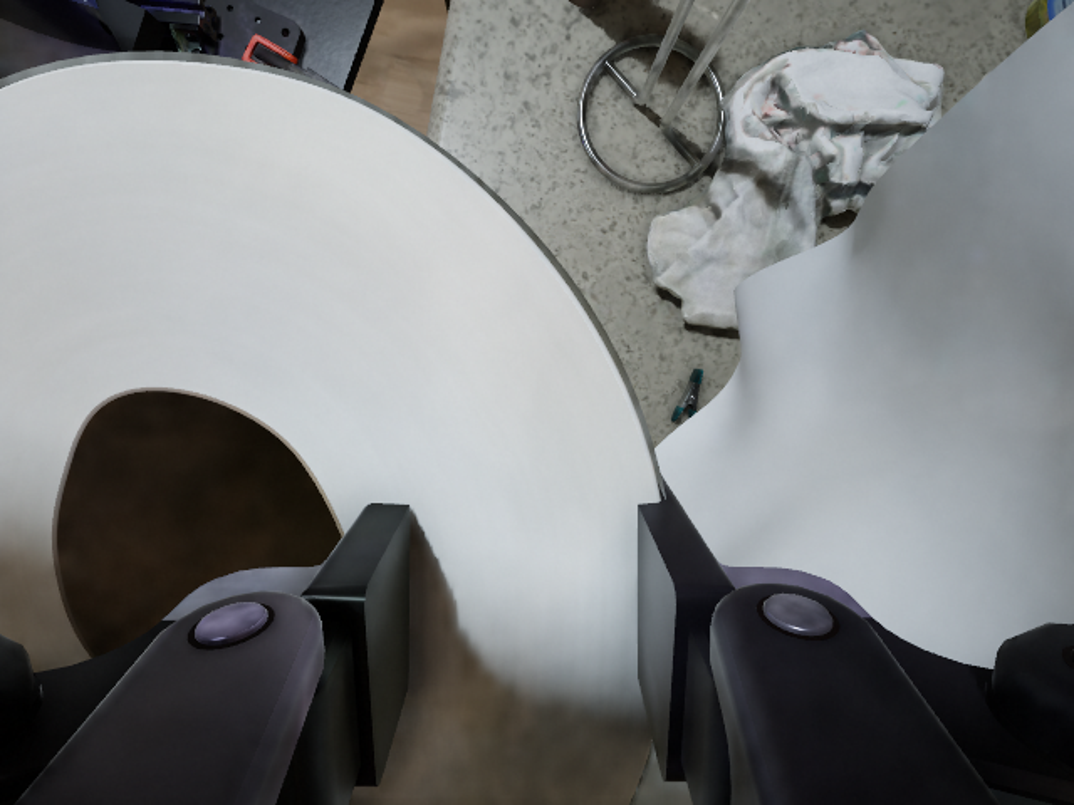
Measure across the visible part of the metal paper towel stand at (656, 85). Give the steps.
Physical size: about 13.2 cm
Endpoints: (637, 192), (668, 26)
Size in pixels = sqrt((668 - 637)^2 + (192 - 26)^2) = 169 px
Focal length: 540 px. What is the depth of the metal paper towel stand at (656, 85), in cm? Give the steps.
Distance = focal length * physical size / size in pixels = 540 * 13.2 / 169 = 42.2 cm
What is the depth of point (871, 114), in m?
0.436
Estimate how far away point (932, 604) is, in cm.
11.0
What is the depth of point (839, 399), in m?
0.189
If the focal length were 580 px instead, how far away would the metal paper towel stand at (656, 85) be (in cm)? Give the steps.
Distance = focal length * physical size / size in pixels = 580 * 13.2 / 169 = 45.3 cm
